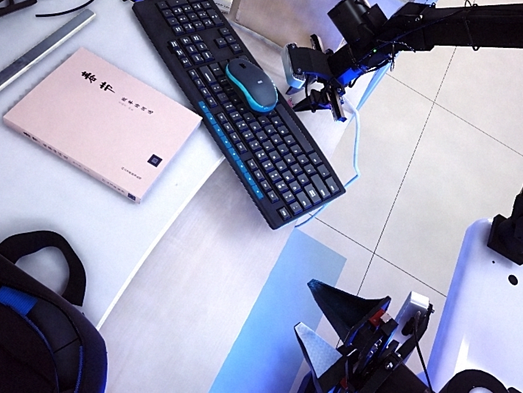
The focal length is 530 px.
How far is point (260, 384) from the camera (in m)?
1.417
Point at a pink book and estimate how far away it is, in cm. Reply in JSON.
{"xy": [119, 151], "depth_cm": 72.0}
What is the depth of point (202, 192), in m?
0.816
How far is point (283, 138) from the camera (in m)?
0.820
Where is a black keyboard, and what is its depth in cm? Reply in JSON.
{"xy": [264, 147], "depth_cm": 79.9}
